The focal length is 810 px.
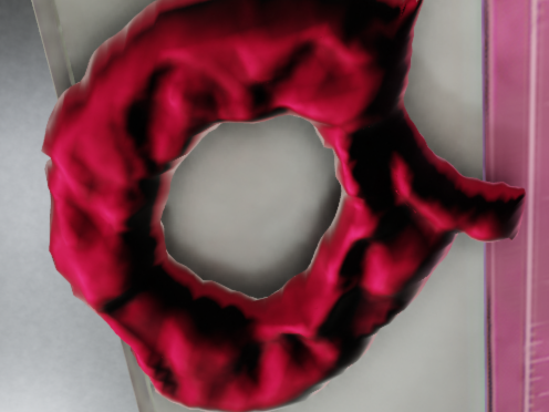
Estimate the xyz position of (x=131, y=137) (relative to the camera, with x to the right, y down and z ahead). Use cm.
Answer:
(-2.9, -1.4, 17.1)

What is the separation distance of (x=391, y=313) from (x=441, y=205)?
30 mm

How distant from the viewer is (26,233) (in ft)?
1.705

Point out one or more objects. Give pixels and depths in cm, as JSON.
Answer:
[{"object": "red scrunchie", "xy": [330, 47], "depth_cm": 16.9}]

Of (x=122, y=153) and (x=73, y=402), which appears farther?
(x=73, y=402)

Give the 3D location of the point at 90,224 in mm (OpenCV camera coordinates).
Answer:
(-39, 4, 177)

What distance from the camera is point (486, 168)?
0.663 feet

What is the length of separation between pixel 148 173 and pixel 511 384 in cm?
12.5

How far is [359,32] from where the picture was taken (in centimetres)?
17.0

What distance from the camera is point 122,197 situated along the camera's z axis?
17.3cm

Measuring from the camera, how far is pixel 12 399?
0.560 metres

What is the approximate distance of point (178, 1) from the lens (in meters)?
0.168

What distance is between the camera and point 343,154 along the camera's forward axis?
177 mm

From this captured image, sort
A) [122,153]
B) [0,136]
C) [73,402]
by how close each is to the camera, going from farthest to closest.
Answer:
[73,402] → [0,136] → [122,153]

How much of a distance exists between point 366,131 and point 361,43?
0.019m

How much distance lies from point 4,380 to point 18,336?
0.036m

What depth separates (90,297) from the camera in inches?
7.07
